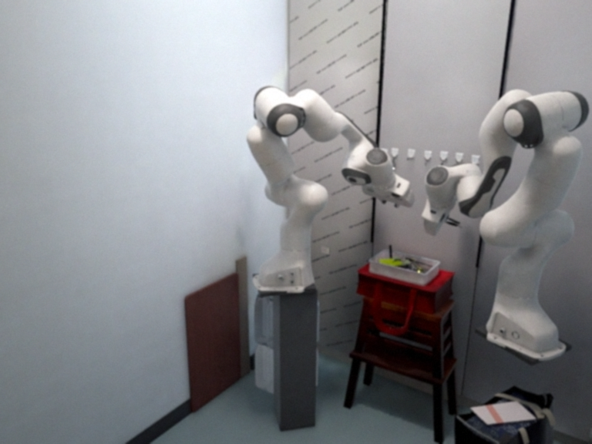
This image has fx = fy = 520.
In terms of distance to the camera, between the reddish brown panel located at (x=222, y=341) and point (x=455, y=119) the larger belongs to the reddish brown panel located at (x=222, y=341).
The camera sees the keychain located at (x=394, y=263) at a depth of 6.7 ft.
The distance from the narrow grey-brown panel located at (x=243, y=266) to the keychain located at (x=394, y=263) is 2.1 ft.
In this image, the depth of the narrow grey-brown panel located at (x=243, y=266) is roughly 7.4 ft.
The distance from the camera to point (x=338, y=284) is 7.8 ft.
